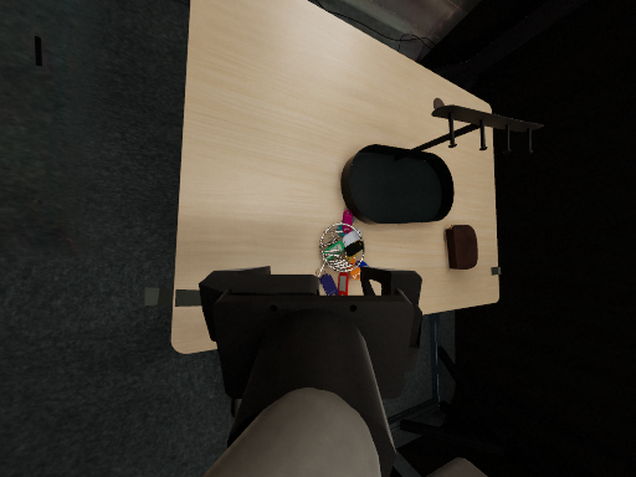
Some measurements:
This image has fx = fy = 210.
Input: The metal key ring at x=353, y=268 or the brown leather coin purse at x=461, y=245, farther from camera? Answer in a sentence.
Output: Ranking the metal key ring at x=353, y=268 and the brown leather coin purse at x=461, y=245 by depth, the farther comes out as the brown leather coin purse.
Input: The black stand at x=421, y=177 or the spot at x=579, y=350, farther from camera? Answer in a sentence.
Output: Ranking the black stand at x=421, y=177 and the spot at x=579, y=350 by depth, the farther comes out as the spot at x=579, y=350.
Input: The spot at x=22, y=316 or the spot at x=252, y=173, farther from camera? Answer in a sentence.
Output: Ranking the spot at x=22, y=316 and the spot at x=252, y=173 by depth, the farther comes out as the spot at x=22, y=316.
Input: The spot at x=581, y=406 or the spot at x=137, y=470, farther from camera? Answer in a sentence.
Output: Ranking the spot at x=581, y=406 and the spot at x=137, y=470 by depth, the farther comes out as the spot at x=581, y=406.
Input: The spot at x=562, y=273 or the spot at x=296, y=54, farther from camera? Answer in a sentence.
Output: Ranking the spot at x=562, y=273 and the spot at x=296, y=54 by depth, the farther comes out as the spot at x=562, y=273.
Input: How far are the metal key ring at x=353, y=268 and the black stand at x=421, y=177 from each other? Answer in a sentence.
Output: The distance from the metal key ring at x=353, y=268 to the black stand at x=421, y=177 is 289 millimeters.
